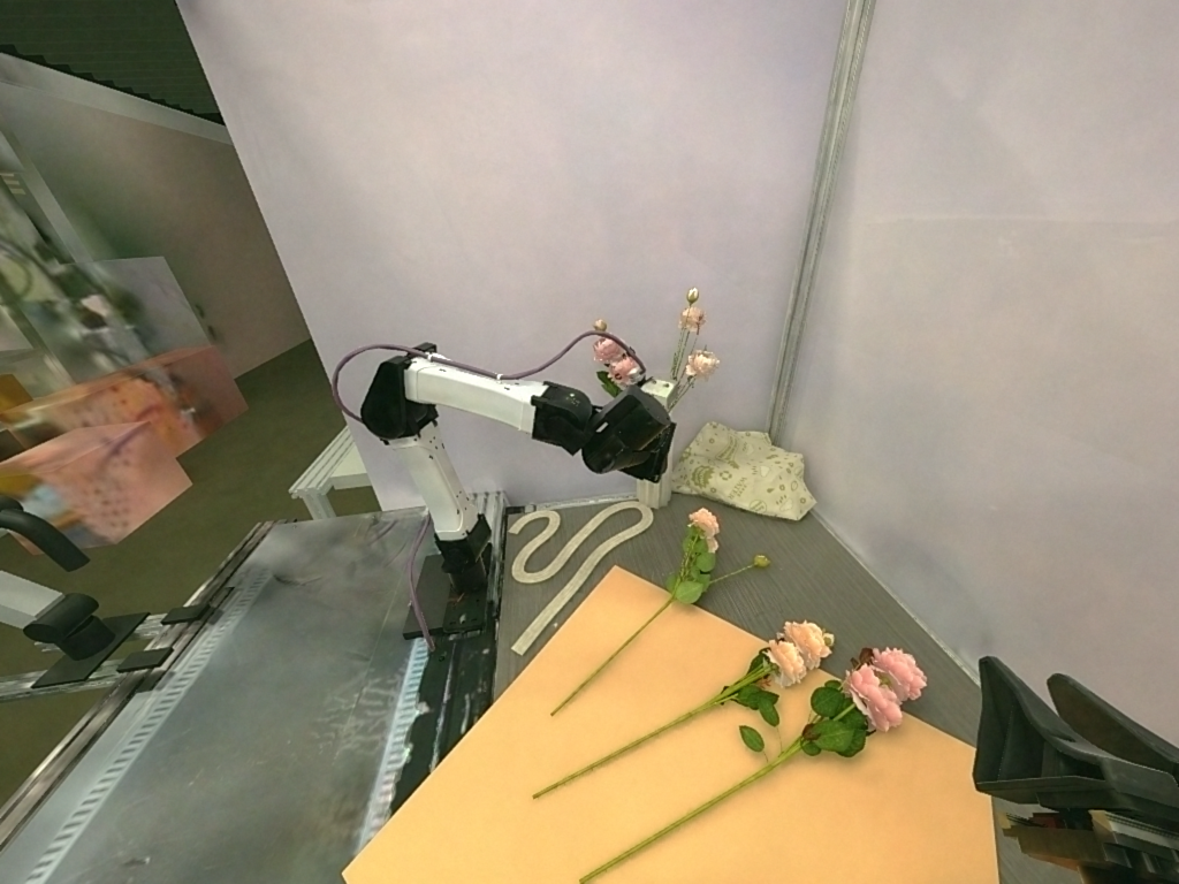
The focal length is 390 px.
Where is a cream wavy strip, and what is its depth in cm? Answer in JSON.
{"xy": [550, 614], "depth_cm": 70.2}
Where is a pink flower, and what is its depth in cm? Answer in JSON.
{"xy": [847, 722], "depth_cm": 50.4}
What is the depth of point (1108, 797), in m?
0.161
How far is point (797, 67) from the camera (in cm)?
68.9
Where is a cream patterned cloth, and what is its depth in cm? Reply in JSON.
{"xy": [715, 472], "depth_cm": 93.0}
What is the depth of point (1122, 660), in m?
0.438
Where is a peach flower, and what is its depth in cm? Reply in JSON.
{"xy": [798, 642], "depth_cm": 59.2}
